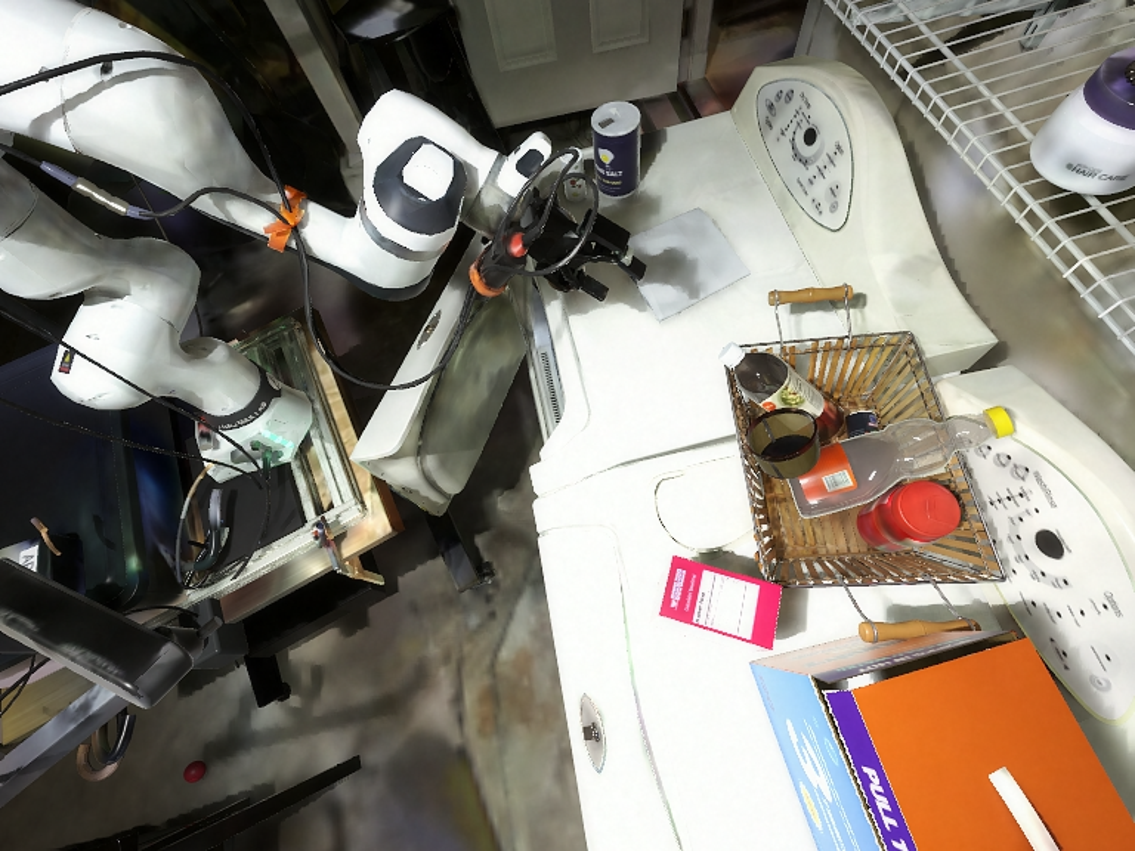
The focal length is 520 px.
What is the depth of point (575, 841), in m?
1.35
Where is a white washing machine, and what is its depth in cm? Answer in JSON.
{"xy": [636, 808], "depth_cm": 64.2}
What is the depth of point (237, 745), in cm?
153.4
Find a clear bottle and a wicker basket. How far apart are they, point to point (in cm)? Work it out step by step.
Clear bottle: at (866, 476), depth: about 63.0 cm
Wicker basket: at (791, 545), depth: about 68.8 cm
Gap in the image plane: about 11.8 cm
Depth gap = 68.8 - 63.0 = 5.8 cm
Straight-line distance = sqrt(gap in the image plane^2 + depth gap^2) = sqrt(11.8^2 + 5.8^2) = 13.1 cm
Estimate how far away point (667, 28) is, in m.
1.96
